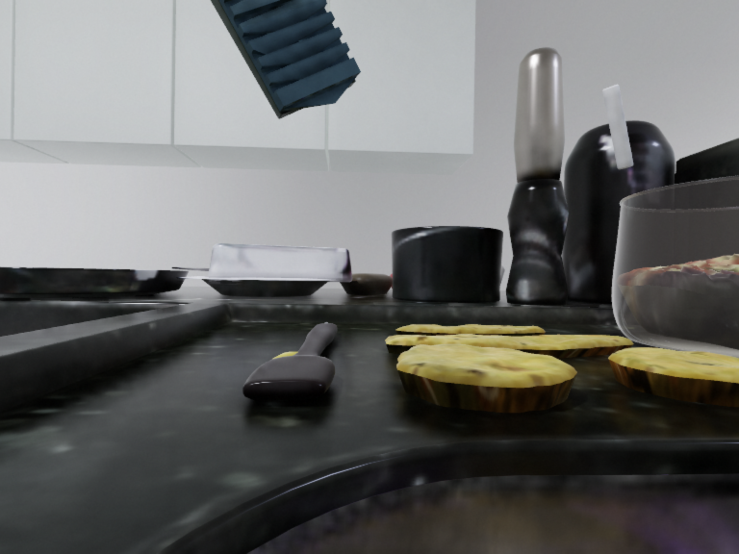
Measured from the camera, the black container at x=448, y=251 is 50.2 centimeters away.
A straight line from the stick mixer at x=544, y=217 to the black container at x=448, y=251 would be 11.6 centimeters long.
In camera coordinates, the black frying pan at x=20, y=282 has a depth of 43.1 centimeters.
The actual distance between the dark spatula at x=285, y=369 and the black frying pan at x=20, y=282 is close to 42.2 centimeters.
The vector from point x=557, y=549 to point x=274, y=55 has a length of 16.3 centimeters.
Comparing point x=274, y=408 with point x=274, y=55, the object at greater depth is point x=274, y=408.
